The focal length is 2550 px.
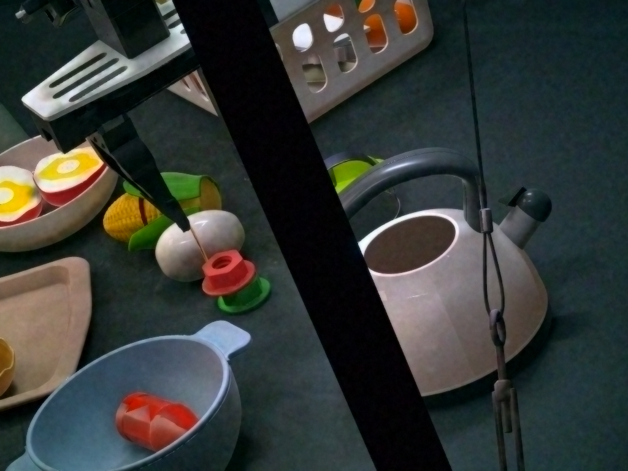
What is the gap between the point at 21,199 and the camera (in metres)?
1.712

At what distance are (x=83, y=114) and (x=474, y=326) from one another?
0.269 metres

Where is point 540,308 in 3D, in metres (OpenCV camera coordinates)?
(0.125, 0.040, 1.403)

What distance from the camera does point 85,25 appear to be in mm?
1955

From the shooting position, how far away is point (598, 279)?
1.439 metres

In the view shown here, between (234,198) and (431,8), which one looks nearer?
(234,198)

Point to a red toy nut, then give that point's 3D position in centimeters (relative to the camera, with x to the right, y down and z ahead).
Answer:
(232, 270), at (-4.9, 2.1, 153.0)

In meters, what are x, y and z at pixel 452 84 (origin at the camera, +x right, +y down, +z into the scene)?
(0.092, -0.100, 1.681)

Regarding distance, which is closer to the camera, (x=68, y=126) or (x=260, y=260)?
(x=68, y=126)

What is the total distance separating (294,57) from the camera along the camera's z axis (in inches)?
65.44

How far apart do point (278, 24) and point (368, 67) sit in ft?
0.329

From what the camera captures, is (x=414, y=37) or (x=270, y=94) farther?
(x=414, y=37)

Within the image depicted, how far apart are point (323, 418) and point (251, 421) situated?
4.7 cm

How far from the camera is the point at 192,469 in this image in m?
1.361

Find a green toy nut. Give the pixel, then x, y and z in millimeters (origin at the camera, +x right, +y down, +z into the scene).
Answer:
(253,289), at (-36, 33, 1538)

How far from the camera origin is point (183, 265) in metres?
1.564

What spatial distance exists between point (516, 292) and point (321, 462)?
14.1 centimetres

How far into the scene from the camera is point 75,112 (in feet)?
4.808

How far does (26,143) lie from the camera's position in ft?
5.751
